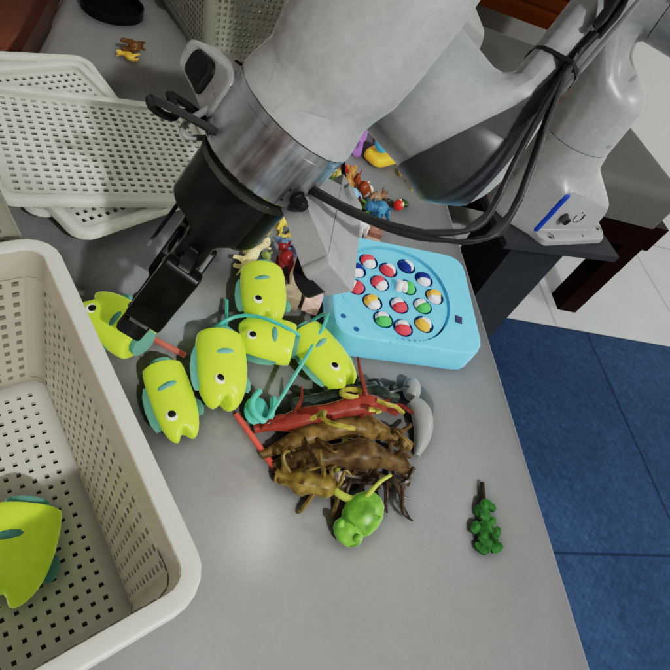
camera-to-small green toy located at (x=495, y=547) distance ... 46.7 centimetres.
the basket lid located at (x=110, y=198) z-depth ... 53.8 centimetres.
distance from the basket lid located at (x=110, y=198) to the small green toy located at (x=495, y=547) ... 51.6 centimetres.
